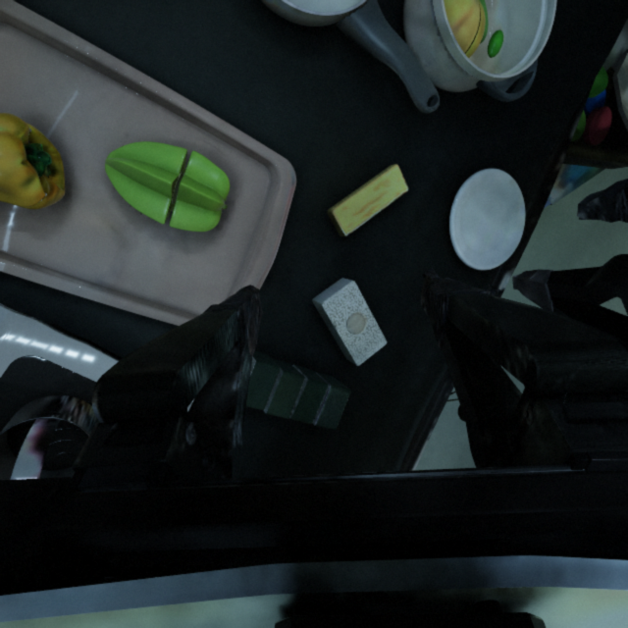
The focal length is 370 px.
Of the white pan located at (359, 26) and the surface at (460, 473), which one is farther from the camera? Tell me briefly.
The white pan located at (359, 26), I'd say.
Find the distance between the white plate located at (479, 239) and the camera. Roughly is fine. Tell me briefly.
Around 38 centimetres.
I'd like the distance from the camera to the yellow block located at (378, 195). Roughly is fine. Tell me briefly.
32 centimetres or so.
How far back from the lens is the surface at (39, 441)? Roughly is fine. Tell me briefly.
19 centimetres from the camera.
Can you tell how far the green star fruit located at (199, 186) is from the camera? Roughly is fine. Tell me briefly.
Roughly 23 centimetres from the viewpoint.
